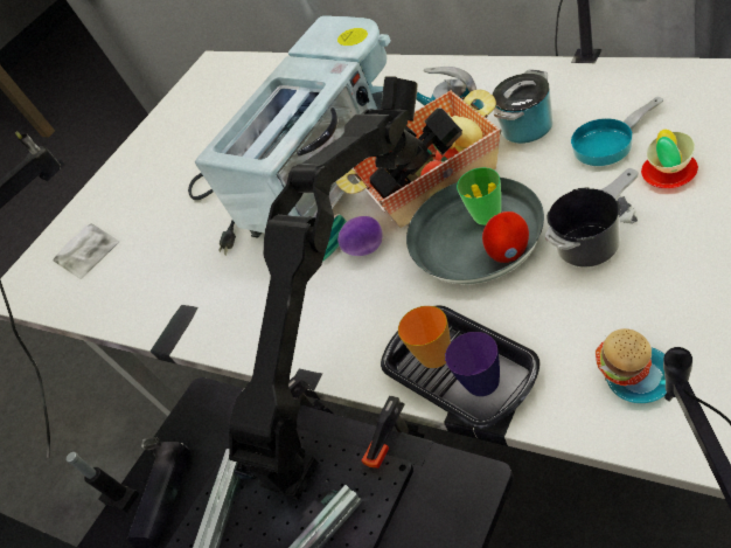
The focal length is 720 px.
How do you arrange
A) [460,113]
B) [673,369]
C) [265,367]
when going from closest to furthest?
[673,369] → [265,367] → [460,113]

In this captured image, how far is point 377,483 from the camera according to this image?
3.336 feet

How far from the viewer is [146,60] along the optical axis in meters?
2.77

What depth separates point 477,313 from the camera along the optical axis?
1190 mm

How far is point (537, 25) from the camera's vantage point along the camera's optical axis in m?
2.06

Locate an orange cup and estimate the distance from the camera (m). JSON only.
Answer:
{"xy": [420, 339], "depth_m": 1.161}

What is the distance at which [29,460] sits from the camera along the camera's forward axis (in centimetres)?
242.1

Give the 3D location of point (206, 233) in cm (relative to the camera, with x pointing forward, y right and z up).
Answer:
(157.6, -32.9, 8.3)

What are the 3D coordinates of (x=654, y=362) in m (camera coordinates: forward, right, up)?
(1.011, 0.423, -0.129)

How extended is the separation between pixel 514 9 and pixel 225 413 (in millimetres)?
1438

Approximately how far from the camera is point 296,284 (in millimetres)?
1001

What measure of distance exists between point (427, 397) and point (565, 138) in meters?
0.63

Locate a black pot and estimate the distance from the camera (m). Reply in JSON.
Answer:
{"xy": [591, 237], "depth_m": 1.107}

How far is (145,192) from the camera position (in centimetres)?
175.1

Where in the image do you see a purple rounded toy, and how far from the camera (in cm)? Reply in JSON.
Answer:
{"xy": [363, 228], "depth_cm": 133.2}

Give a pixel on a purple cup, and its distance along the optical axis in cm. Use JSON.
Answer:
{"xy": [479, 365], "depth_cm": 110.2}

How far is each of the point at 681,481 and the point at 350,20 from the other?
110.5 centimetres

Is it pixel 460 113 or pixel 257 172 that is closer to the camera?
pixel 257 172

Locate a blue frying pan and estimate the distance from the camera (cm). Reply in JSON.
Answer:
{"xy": [594, 146], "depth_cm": 135.4}

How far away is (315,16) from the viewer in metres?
2.34

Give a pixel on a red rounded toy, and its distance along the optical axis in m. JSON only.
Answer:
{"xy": [509, 244], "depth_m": 1.189}

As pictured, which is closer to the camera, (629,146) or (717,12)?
(629,146)

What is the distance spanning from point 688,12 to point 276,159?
123.7cm
